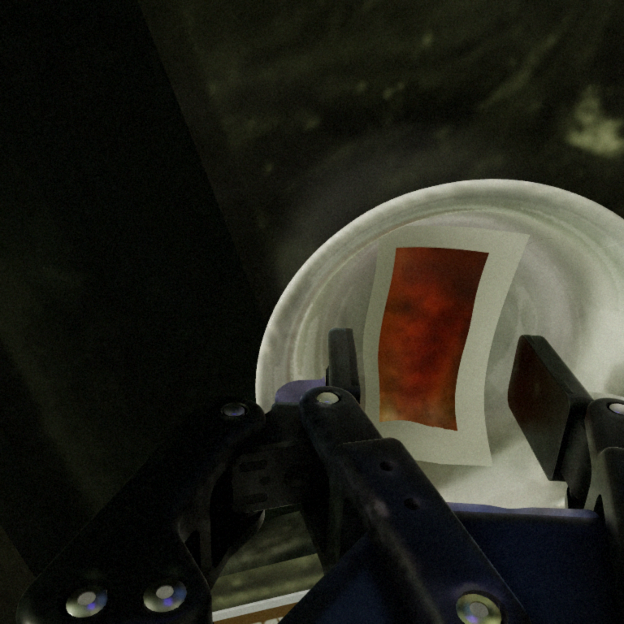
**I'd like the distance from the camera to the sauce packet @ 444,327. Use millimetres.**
201

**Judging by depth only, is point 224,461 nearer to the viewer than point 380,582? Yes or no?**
no

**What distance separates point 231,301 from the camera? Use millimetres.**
749

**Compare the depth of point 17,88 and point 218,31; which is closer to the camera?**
point 218,31

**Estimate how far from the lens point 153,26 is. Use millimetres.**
178

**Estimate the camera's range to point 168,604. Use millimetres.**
75

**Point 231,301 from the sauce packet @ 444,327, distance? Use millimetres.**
568

